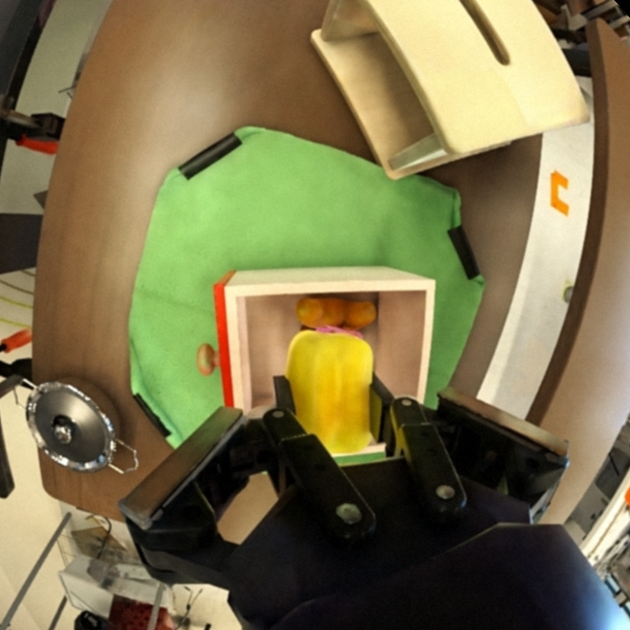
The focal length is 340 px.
- Does the pot seen at (86, 387) sit beyond the 40 cm mark from the camera?
- No.
- Does the wooden box seen at (413, 66) sit beyond the 33 cm mark from the camera?
- No.
- Does the spot at (384, 372) sit beyond the 47 cm mark from the camera?
- No.
- Does the spot at (337, 76) sit beyond the 10 cm mark from the camera?
- Yes.
- Does the spot at (269, 453) sit beyond the 18 cm mark from the camera?
- No.
- Does the spot at (336, 229) sit beyond the 60 cm mark from the camera?
- No.
